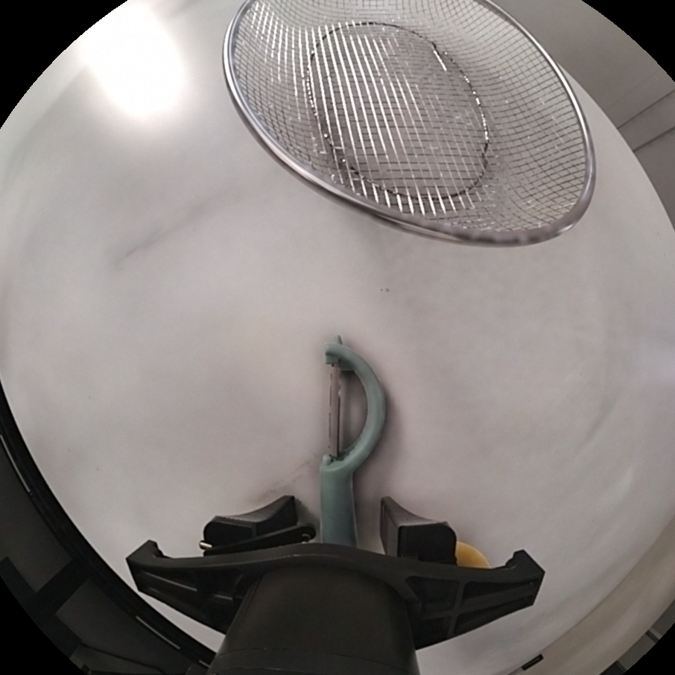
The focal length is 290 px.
Operator: What's the depth to the silver wire mesh basket at (277, 152)? Tell me briefly.
Robot: Maybe 0.091 m.
Operator: how far the silver wire mesh basket at (277, 152) from the green peeler at (336, 492)
Tell me briefly.
Robot: It comes to 0.160 m.
Operator: How far does the green peeler at (336, 492) lie from the point of view of this shot? Tell me briefly.
Robot: 0.138 m.
